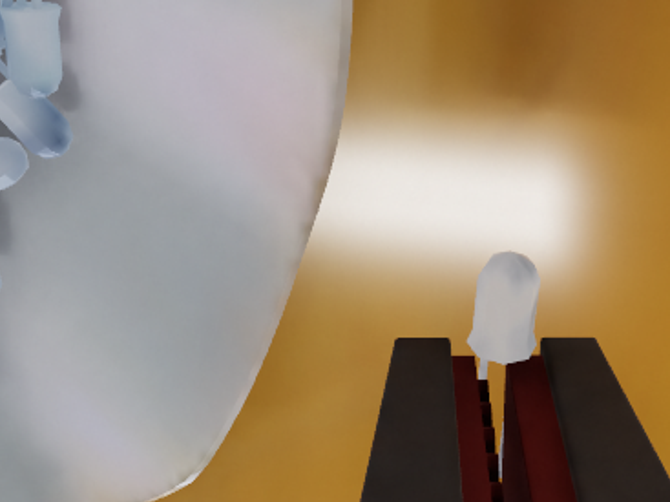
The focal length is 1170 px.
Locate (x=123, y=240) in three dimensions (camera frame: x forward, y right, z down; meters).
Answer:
(0.121, -0.021, -0.001)

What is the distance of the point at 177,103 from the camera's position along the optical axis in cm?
11.1

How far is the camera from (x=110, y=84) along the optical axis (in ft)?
0.38

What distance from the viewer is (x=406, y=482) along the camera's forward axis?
78mm

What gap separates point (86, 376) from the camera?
126 millimetres

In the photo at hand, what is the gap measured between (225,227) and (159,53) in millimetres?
19

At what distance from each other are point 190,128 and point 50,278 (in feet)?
0.08

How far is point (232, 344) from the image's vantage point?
0.385 feet

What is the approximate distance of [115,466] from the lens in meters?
0.13

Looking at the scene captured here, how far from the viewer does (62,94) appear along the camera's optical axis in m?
0.12

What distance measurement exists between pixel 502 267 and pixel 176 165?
1.58 inches

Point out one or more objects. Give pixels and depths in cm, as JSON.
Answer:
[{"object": "white led", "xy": [497, 316], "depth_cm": 9.2}]

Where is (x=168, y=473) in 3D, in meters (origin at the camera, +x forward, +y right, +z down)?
(0.122, -0.017, 0.023)

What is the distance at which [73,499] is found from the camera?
0.14m
